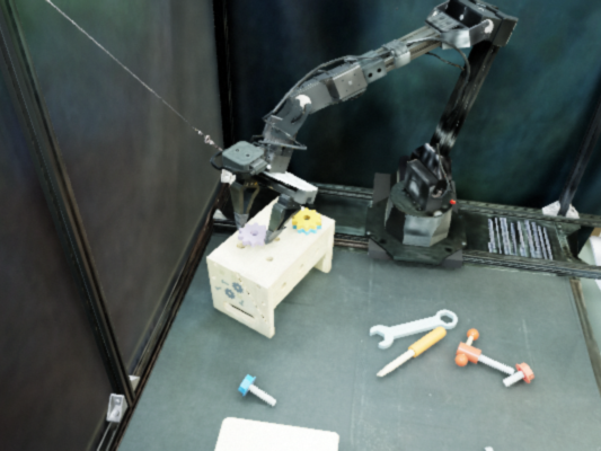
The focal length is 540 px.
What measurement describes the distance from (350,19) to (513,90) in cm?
35.0

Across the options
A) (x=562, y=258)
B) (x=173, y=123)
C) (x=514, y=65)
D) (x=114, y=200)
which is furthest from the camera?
(x=562, y=258)

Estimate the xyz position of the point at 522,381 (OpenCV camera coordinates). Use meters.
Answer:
(0.363, 0.255, 0.875)

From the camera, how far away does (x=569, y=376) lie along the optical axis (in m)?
0.885

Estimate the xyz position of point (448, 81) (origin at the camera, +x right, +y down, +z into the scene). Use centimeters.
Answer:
(30.9, -30.0, 112.4)

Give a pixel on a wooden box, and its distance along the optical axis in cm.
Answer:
[257, 280], 86.4 cm

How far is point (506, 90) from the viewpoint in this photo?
1063 mm

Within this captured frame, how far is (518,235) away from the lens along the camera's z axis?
1.159 metres

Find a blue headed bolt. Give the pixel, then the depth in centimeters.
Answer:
(249, 380), 83.4 centimeters

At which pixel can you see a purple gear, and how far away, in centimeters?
(252, 228), 89.9 centimeters

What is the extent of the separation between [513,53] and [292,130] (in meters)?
0.500

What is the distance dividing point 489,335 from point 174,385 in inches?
21.40

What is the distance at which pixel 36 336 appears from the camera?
0.588m

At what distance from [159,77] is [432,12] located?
1.443 feet

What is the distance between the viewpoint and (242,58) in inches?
43.21

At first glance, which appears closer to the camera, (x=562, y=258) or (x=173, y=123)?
(x=173, y=123)

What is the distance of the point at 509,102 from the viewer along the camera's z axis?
3.519 ft

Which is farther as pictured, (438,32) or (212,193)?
(212,193)

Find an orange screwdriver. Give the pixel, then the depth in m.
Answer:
(426,338), 0.914 m

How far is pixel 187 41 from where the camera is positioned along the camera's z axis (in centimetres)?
92.9

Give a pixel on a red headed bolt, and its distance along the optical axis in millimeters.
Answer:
(522, 373), 863 millimeters

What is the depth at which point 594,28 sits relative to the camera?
946mm
